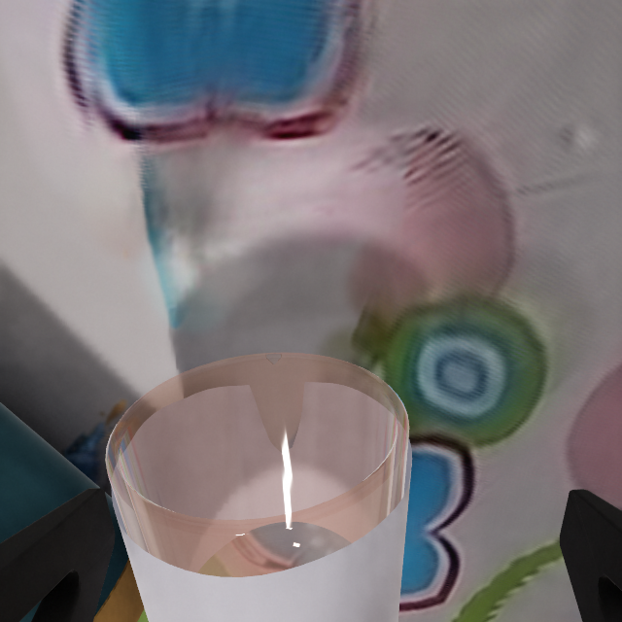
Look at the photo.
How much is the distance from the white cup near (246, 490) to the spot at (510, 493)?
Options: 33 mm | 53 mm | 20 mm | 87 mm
87 mm

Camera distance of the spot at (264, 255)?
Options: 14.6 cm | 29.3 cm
14.6 cm

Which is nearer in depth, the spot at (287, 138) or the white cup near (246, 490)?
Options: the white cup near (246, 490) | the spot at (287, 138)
the spot at (287, 138)

